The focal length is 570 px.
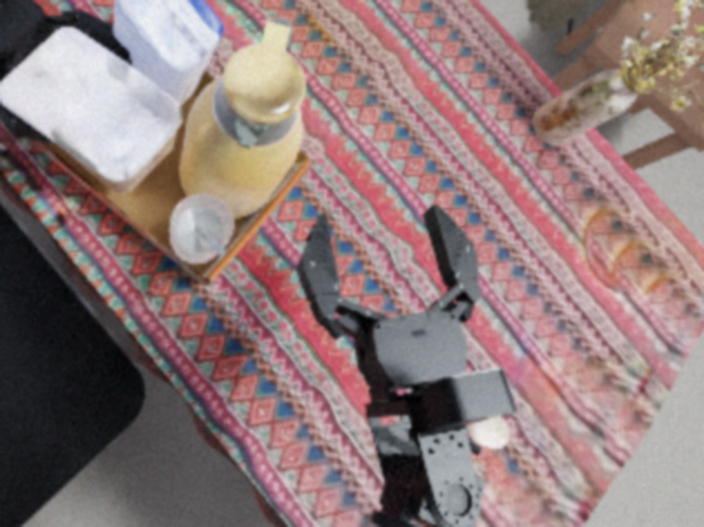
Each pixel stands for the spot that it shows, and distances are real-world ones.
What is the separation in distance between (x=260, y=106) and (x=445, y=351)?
0.265 meters

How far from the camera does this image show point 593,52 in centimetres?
144.6

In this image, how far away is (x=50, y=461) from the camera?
103.2 cm

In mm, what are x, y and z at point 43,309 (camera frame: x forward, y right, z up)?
(1051, -593, -74)

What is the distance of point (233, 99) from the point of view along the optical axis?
0.491 meters

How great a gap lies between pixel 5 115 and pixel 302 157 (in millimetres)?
364

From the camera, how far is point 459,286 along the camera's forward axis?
54.1cm

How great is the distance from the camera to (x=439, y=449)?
45.4 cm

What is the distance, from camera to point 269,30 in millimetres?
516

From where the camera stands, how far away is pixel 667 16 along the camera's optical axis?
1520 mm

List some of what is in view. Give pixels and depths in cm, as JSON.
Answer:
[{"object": "yellow blossom branches", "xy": [667, 50], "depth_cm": 76.5}, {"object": "yellow thermos jug", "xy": [224, 148], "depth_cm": 55.9}, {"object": "floral vase", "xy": [602, 92], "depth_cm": 82.6}]

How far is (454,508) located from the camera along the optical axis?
0.455 m

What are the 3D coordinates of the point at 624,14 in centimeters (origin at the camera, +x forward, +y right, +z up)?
(147.4, 68.9, 66.4)

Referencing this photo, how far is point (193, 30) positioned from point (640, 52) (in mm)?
592

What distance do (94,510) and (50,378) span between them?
1.460 feet
